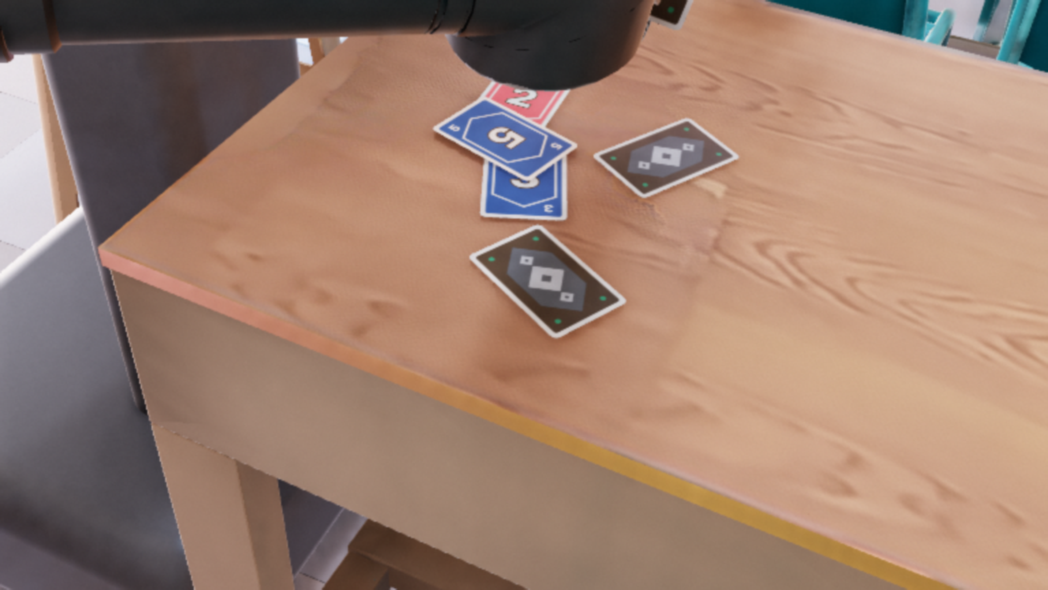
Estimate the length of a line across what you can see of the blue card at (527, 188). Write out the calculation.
True span ≈ 5.3 cm
Endpoints: (482, 188), (566, 188)
Span in the image = 566 − 482 = 84 px
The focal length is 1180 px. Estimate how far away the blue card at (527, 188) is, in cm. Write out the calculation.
Distance = focal length × true span / span in the image = 1180 × 5.3 / 84 = 74.5 cm
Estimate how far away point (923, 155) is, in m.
0.794
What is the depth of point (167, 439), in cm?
80.1
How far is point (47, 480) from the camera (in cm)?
110.7
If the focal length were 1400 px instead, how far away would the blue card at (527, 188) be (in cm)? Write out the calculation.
Distance = focal length × true span / span in the image = 1400 × 5.3 / 84 = 88.3 cm
